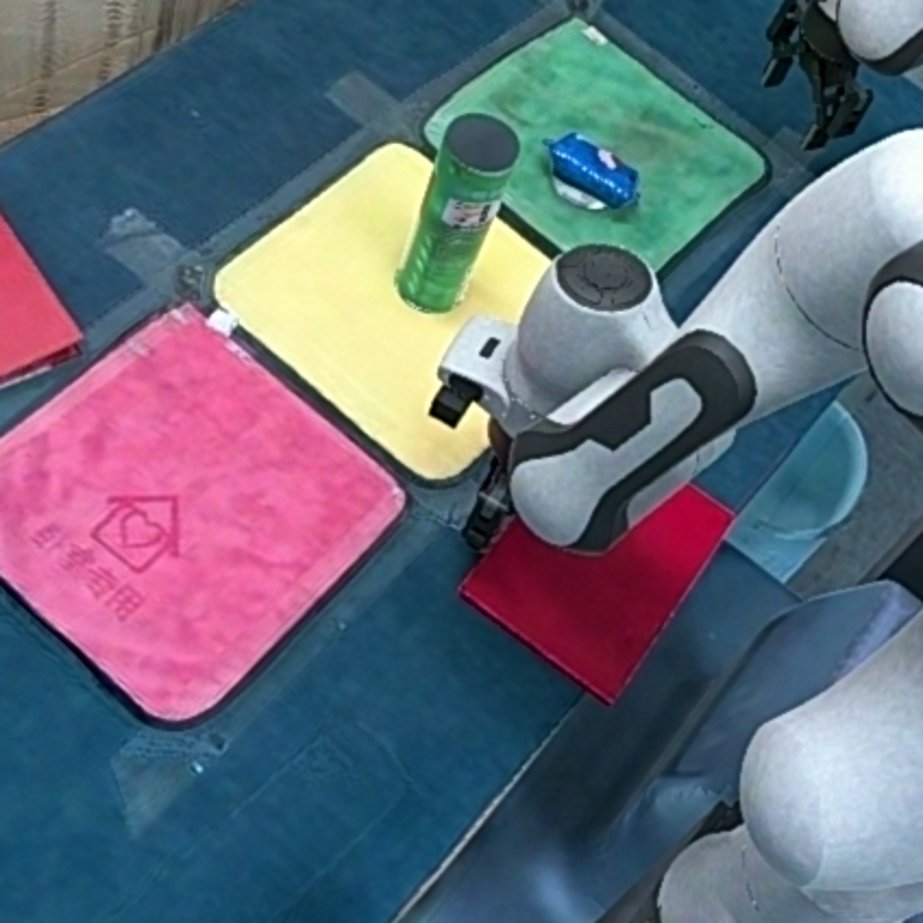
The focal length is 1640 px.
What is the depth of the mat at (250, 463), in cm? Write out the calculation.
Physical size ≈ 29.5 cm
Edges: (93, 320), (341, 546)
Size in the image = √((341 - 93)² + (546 - 320)²) = 336 px
Depth = focal length × physical size / size in the image = 1640 × 29.5 / 336 = 144.0 cm
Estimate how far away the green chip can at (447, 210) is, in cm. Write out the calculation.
Physical size ≈ 6.3 cm
Edges: (422, 202), (491, 225)
Size in the image = √((491 - 422)² + (225 - 202)²) = 73 px
Depth = focal length × physical size / size in the image = 1640 × 6.3 / 73 = 141.5 cm
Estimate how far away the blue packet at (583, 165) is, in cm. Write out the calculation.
Physical size ≈ 11.8 cm
Edges: (542, 141), (639, 199)
Size in the image = √((639 - 542)² + (199 - 141)²) = 113 px
Depth = focal length × physical size / size in the image = 1640 × 11.8 / 113 = 171.3 cm
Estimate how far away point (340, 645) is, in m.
1.301
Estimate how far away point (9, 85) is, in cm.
184.7
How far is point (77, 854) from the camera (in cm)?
115.6
